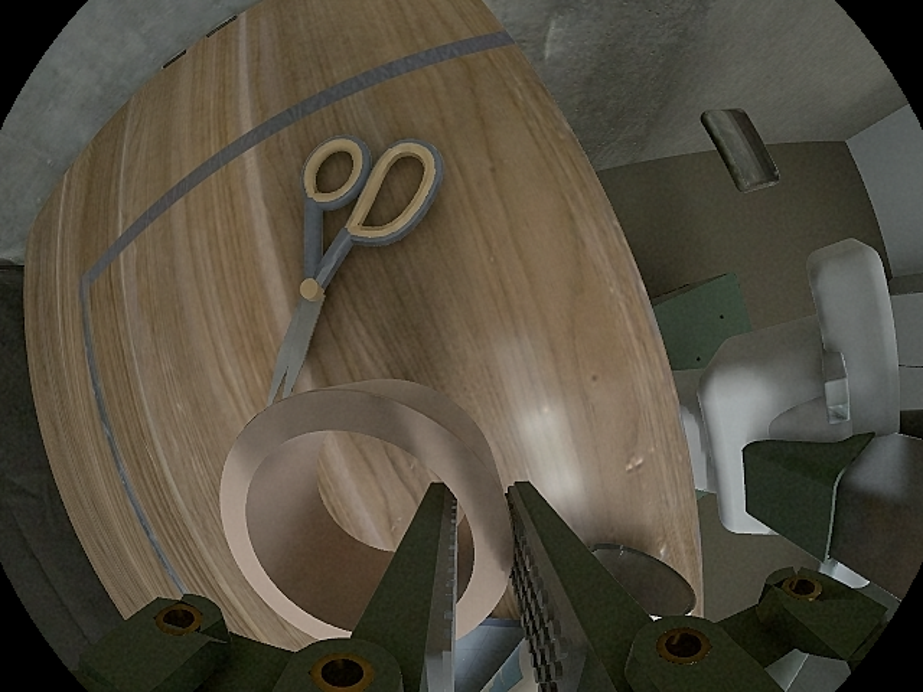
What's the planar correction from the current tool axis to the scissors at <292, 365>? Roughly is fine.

11 centimetres to the left and 5 centimetres up

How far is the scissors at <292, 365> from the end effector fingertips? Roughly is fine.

16 centimetres

